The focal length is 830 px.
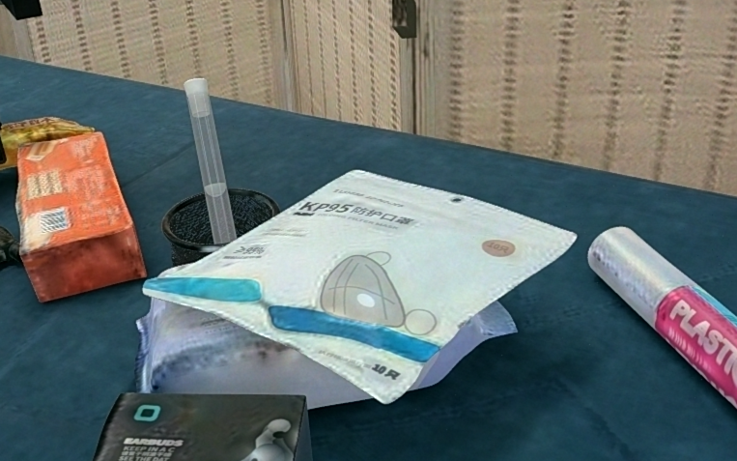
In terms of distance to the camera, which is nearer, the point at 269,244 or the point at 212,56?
the point at 269,244

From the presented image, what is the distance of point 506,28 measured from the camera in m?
0.951

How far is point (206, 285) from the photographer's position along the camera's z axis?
532 millimetres

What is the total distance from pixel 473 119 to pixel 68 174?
47.6cm

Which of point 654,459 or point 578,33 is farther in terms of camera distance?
point 578,33

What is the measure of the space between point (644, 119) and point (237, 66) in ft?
2.202

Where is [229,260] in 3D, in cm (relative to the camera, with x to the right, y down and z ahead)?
(-9.4, 2.0, 56.1)

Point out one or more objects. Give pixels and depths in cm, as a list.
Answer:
- orange box (74, 240): 67.7 cm
- clear stoppered test tube (205, 114): 65.7 cm
- plastic wrap roll (715, 344): 55.7 cm

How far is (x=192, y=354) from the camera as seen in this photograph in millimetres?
512

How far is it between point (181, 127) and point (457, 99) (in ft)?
1.098

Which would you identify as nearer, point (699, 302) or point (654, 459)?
point (654, 459)

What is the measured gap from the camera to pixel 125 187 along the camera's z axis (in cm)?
86.9

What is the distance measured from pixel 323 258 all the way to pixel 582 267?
0.270 meters

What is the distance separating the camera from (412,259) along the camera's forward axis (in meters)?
0.535

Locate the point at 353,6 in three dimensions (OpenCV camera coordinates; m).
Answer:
(-0.020, -0.291, 1.071)

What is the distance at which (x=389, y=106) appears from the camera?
1.049m

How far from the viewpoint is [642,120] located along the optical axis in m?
1.023

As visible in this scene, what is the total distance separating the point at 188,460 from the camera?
16.94 inches
